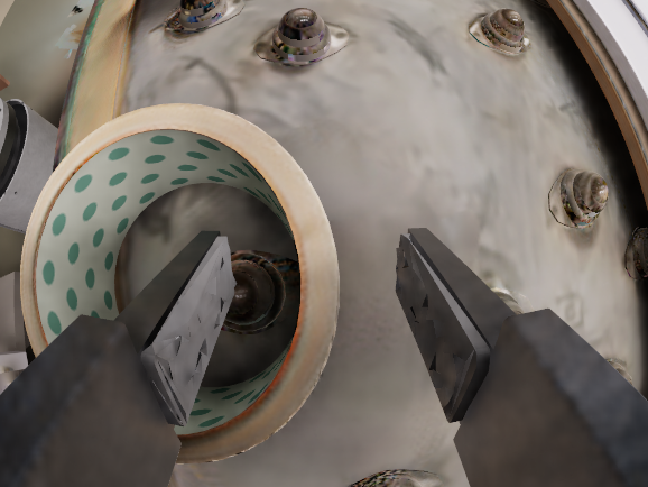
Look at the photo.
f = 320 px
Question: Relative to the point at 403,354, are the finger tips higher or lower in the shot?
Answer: Higher.

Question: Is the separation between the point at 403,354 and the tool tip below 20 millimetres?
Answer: No.

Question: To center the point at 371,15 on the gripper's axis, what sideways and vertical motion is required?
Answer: 30 millimetres right, 84 millimetres up.

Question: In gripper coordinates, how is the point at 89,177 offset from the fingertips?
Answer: 67 millimetres left, 18 millimetres up, 15 millimetres forward.

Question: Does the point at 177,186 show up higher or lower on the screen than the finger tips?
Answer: Higher.

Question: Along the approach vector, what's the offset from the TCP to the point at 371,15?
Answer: Approximately 102 millimetres.

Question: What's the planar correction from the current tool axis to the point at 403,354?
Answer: 31 millimetres right, 48 millimetres down.

